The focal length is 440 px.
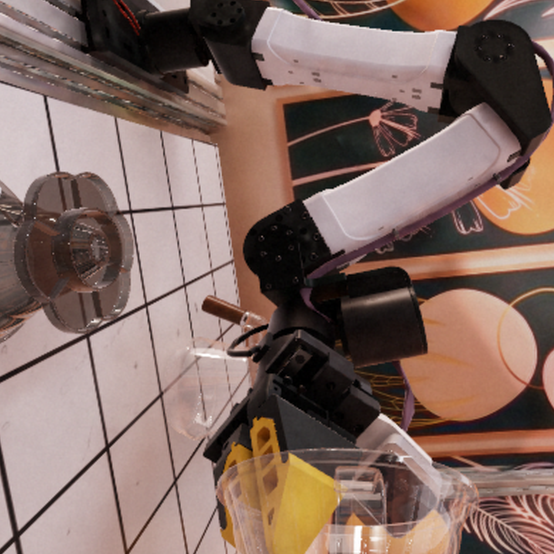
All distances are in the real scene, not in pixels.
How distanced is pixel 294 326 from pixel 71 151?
0.24 metres

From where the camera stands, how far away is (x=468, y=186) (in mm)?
355

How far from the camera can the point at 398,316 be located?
0.32m

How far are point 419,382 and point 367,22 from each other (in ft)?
2.21

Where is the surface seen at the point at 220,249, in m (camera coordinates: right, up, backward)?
(-0.087, 0.047, -0.731)

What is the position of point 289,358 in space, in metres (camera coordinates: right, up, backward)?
(0.009, -0.048, -0.268)

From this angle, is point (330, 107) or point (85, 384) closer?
point (85, 384)

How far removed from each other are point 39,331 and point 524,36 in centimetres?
45.4

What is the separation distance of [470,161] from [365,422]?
0.22 meters

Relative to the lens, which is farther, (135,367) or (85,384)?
(135,367)

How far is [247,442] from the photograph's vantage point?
0.843 feet

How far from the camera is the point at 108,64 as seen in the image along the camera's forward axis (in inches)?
17.95

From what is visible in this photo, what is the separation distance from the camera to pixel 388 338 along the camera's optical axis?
325 mm

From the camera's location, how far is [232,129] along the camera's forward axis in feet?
2.69

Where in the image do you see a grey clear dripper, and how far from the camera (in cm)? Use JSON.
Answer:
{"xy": [31, 249], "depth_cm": 24.2}

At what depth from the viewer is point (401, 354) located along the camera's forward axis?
333 mm

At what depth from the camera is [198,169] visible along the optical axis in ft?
2.18

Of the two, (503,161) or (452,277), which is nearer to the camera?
(503,161)
